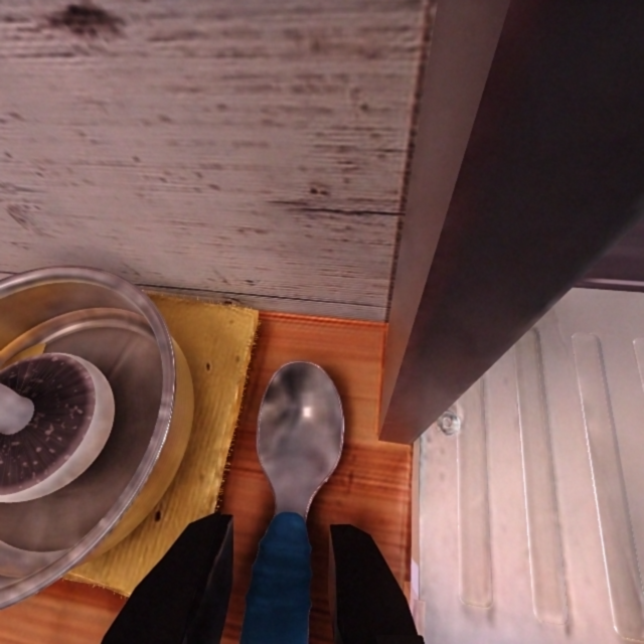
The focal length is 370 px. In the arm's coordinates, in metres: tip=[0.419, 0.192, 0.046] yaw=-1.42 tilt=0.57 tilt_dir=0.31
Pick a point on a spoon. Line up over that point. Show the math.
Spoon: pixel (300, 467)
Going straight down, the gripper lands at: (286, 556)
Offset right in the picture ≈ 0.003 m
Offset up in the picture ≈ 0.026 m
Picture right, in the arm's axes = (cos(yaw), sin(yaw)) = (cos(-1.42), sin(-1.42)) = (0.150, -0.989)
Picture up, in the arm's axes = (-sin(yaw), cos(yaw)) = (0.989, 0.150)
Move = offset right · picture right + offset up · picture up = 0.003 · (0.150, -0.989) + 0.026 · (0.989, 0.150) = (0.026, 0.001) m
Target = tip + move = (0.419, 0.192) + (0.026, 0.001) = (0.445, 0.193) m
Length of the move = √(0.026² + 0.001²) = 0.026 m
Lined up before the move (within 0.02 m)? 0.026 ≥ 0.02, so no
